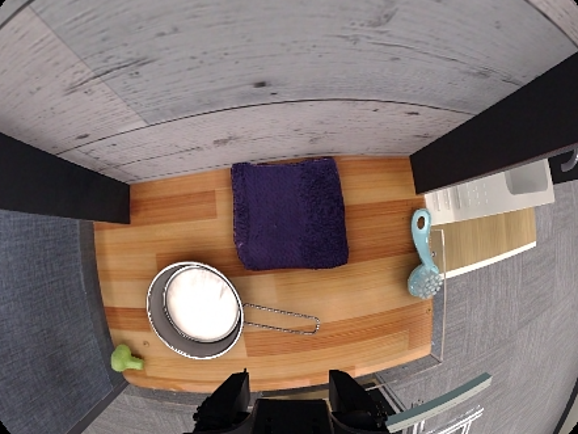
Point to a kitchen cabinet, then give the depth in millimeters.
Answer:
(492, 261), 382 millimeters

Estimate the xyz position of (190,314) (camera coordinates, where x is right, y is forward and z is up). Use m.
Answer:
(-0.104, 0.231, -0.103)

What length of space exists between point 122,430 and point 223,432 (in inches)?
58.59

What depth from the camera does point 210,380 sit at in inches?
8.95

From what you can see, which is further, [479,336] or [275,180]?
[479,336]

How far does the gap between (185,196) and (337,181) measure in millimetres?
158

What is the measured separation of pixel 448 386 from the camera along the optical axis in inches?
32.86

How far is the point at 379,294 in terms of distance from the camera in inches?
9.67

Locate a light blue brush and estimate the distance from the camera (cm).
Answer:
[423, 283], 21.9 cm

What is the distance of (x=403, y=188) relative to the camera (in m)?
0.256

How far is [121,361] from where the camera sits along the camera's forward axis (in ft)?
0.654

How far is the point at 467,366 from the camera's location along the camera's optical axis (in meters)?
0.847

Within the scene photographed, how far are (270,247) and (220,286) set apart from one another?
0.216 feet

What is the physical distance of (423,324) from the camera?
9.69 inches

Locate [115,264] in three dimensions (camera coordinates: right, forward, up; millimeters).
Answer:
(-199, 230, -55)

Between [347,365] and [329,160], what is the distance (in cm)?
22.7

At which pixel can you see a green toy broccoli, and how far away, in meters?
(119, 361), 0.198 meters

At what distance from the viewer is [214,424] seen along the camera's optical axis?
0.085 meters

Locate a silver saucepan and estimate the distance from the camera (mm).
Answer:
(180,311), 230 mm

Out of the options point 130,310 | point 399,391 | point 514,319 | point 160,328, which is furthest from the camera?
point 514,319

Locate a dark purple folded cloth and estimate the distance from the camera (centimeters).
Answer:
[269,224], 23.6 centimeters
